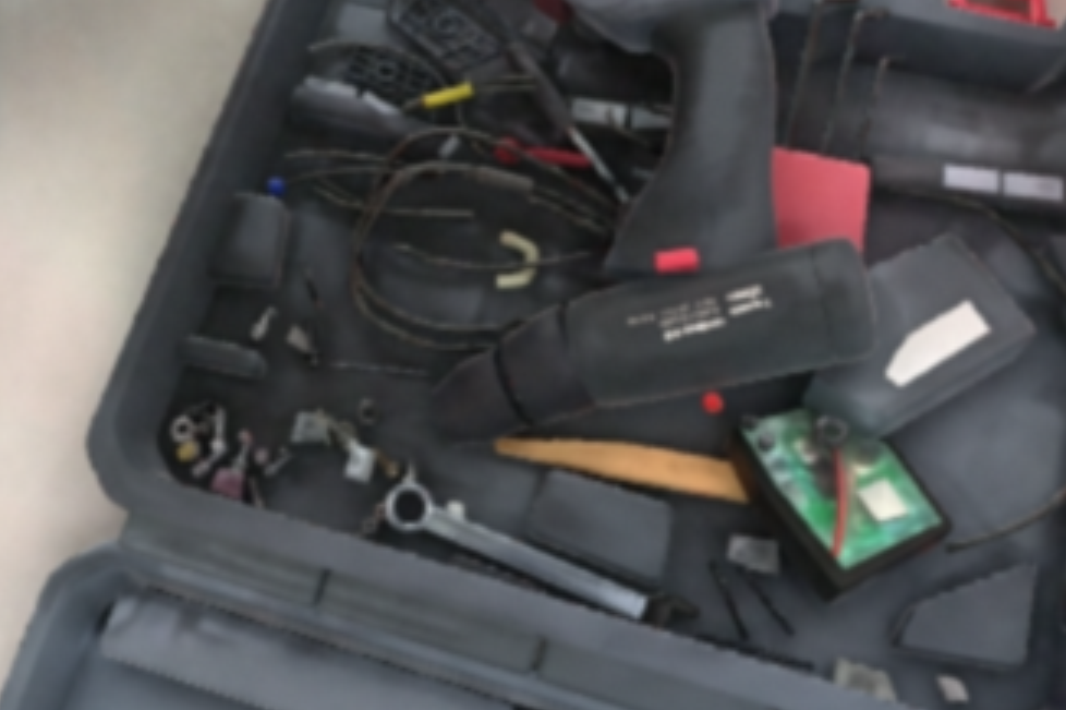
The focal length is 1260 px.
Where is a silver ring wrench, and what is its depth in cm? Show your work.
Position in the image: (531, 561)
Edges: (387, 497), (666, 617)
Apparent span = sqrt((666 - 387)^2 + (617 - 497)^2) = 304 px
Actual span: about 12.6 cm
Distance from the camera = focal length * actual span / apparent span = 1260 * 12.6 / 304 = 52.2 cm
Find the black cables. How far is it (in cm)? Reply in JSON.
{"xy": [358, 289], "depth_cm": 56.9}
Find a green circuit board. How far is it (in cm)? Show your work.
Position in the image: (881, 512)
Edges: (775, 413), (894, 572)
Apparent span = sqrt((894 - 775)^2 + (572 - 413)^2) = 199 px
Actual span: about 7.6 cm
Distance from the camera = focal length * actual span / apparent span = 1260 * 7.6 / 199 = 48.1 cm
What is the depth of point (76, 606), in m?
0.52
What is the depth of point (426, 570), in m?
0.49
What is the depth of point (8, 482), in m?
0.57
